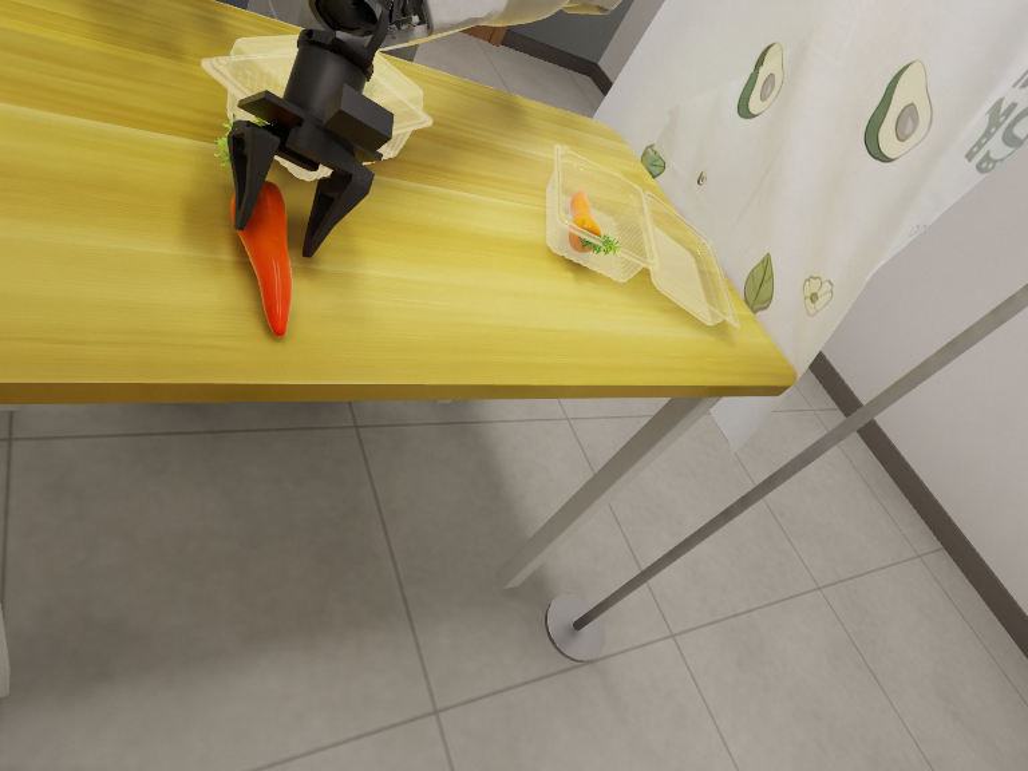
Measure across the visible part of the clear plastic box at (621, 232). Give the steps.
Physical span ≈ 28.6 cm
Edges: (546, 191), (728, 290)
Span in pixels = √((728 − 546)² + (290 − 191)²) = 207 px
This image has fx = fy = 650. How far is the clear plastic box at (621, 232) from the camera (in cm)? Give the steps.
Distance = focal length × physical span / span in pixels = 650 × 28.6 / 207 = 89.8 cm
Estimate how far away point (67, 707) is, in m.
0.896
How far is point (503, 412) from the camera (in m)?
1.666
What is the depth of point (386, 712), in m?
1.081
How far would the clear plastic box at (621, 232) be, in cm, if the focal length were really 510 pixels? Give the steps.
Distance = focal length × physical span / span in pixels = 510 × 28.6 / 207 = 70.5 cm
